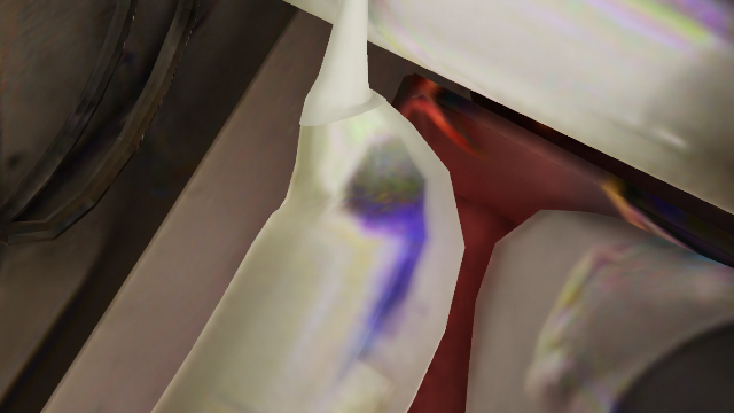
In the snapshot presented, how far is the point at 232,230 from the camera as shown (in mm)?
415

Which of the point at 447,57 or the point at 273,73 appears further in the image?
the point at 273,73

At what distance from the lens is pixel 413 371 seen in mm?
333

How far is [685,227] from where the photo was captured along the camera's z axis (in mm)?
351

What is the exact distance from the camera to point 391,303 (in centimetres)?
32.6

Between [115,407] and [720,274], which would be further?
[115,407]

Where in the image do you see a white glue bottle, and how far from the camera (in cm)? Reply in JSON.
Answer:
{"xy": [334, 313], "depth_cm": 32.2}

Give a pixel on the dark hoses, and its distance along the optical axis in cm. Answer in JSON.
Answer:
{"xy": [117, 37], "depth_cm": 44.6}

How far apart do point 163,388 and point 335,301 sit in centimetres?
9.1

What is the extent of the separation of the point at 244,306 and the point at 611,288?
0.267 feet

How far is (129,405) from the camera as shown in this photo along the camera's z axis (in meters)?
0.40

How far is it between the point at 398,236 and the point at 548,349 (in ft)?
0.15

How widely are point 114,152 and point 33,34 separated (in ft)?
0.23

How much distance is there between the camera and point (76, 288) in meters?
0.43

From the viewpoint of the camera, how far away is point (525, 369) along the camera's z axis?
0.35 meters

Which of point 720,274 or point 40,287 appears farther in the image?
point 40,287

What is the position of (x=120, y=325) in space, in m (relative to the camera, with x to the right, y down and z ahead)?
(-0.063, 0.030, 0.407)

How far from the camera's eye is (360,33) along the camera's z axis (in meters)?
0.34

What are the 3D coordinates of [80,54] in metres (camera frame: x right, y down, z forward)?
(-0.084, -0.045, 0.469)
